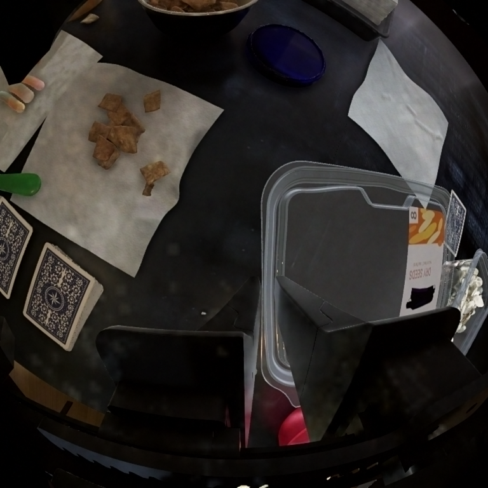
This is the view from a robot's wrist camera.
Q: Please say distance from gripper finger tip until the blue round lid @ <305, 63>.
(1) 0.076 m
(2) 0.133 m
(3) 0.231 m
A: 3
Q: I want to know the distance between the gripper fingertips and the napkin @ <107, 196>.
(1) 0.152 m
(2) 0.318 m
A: 1
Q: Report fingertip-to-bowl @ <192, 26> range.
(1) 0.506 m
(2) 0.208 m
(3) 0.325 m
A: 2
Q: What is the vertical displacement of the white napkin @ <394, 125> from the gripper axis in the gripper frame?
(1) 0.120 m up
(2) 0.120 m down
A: 1
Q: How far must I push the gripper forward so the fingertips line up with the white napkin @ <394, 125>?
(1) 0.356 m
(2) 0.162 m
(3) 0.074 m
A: 2
